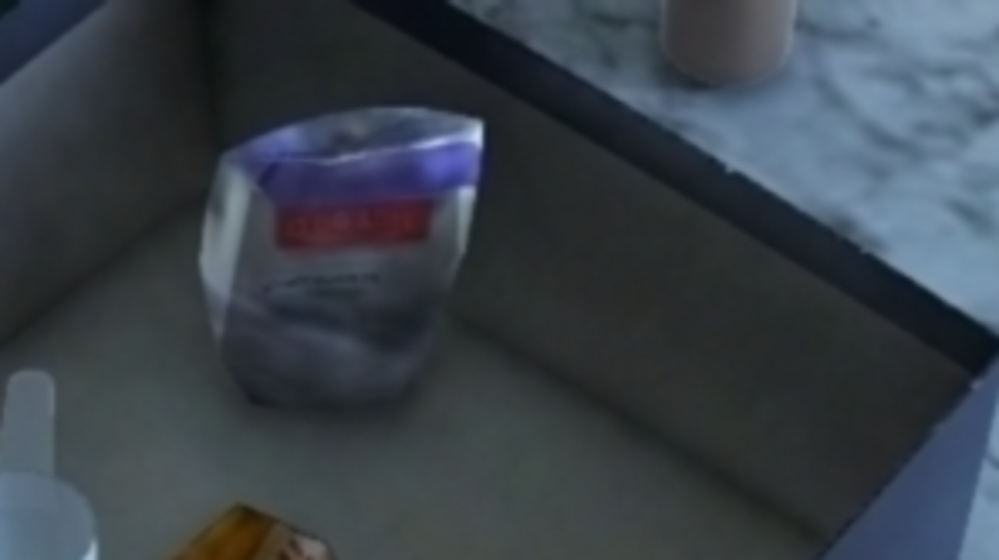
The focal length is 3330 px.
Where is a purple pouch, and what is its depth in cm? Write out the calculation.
Location: (298, 285)
Edge pixels: (202, 240), (455, 272)
Size in the image = sqrt((455 - 202)^2 + (272 - 240)^2) = 255 px
True size ≈ 7.9 cm
Distance = focal length * true size / size in the image = 3330 * 7.9 / 255 = 103.2 cm
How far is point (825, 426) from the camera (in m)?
1.04
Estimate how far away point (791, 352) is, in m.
1.02
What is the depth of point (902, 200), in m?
1.18
